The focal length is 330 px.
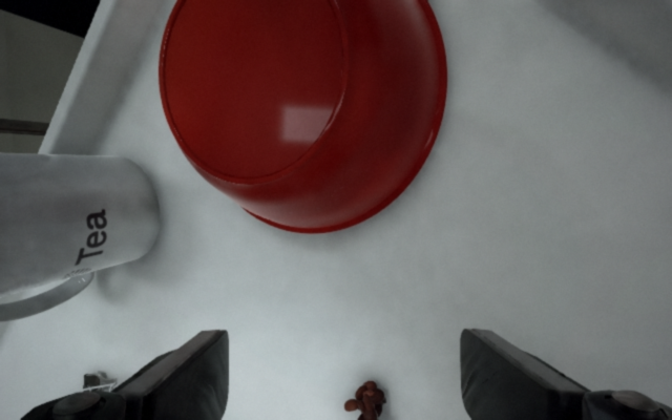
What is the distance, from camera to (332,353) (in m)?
0.208

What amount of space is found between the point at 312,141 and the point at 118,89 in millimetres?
188

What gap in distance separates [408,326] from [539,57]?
151mm

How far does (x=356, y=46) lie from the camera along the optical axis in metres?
0.127

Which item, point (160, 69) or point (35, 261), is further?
point (35, 261)

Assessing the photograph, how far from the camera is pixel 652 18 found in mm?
123

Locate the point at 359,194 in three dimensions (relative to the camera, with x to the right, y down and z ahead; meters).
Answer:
(0.012, -0.008, 0.164)

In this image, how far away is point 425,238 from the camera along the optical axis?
179 mm

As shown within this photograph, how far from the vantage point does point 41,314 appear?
312 mm

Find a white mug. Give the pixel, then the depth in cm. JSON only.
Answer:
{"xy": [75, 239], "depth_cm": 19.2}

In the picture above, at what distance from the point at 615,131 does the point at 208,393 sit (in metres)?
0.184

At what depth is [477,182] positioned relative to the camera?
0.548 ft

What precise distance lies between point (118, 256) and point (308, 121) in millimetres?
180

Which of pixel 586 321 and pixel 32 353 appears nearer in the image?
pixel 586 321

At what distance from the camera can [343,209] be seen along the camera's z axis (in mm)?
171

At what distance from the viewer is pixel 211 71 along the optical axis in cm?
14.8

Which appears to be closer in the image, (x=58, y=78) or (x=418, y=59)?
(x=418, y=59)

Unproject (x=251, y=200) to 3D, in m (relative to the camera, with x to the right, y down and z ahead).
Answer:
(-0.041, -0.005, 0.160)
